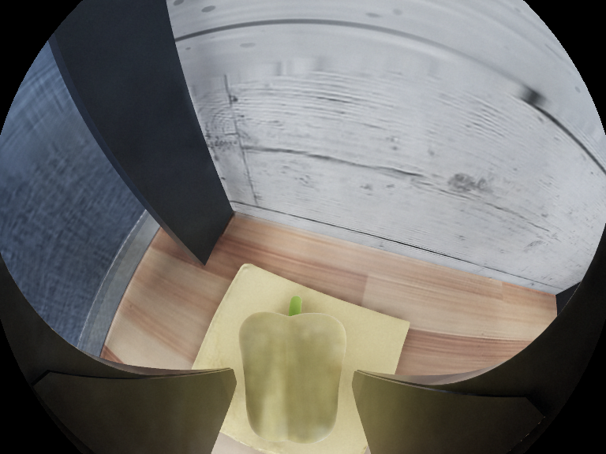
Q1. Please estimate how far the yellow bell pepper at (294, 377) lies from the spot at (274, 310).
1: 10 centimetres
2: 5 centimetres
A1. 2

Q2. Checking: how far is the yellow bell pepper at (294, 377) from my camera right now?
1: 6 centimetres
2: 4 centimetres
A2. 1

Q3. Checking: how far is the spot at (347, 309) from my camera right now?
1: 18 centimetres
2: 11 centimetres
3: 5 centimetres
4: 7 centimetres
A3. 2

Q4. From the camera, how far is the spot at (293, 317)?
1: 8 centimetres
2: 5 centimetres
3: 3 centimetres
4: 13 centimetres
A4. 1

